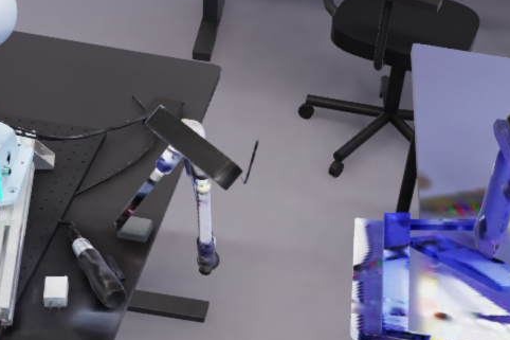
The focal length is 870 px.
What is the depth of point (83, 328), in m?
1.335
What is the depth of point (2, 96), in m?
1.762
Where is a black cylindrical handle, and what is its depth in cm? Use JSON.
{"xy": [84, 249], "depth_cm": 141.9}
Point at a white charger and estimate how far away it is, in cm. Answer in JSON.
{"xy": [56, 298], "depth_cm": 134.6}
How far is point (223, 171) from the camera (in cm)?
108.5
